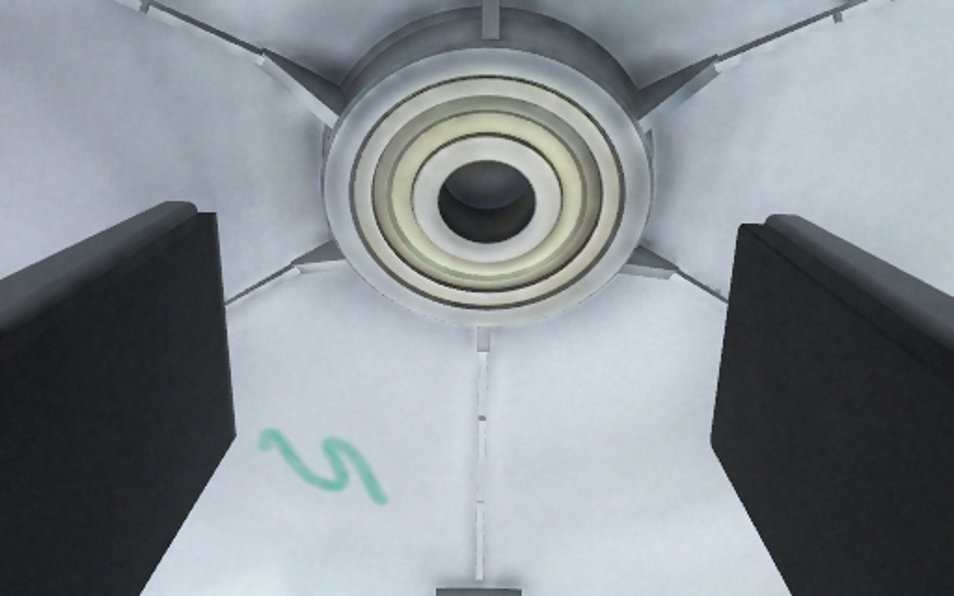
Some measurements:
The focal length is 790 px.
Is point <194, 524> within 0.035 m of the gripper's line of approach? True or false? false
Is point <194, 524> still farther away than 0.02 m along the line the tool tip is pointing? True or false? true
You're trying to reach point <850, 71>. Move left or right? right
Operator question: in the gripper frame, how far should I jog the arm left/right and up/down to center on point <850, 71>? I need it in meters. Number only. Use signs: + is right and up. (+0.044, +0.029)
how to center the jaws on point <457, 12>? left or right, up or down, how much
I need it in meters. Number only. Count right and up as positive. (-0.003, +0.036)
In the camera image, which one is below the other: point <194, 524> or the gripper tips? point <194, 524>
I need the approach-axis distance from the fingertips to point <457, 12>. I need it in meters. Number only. 0.010
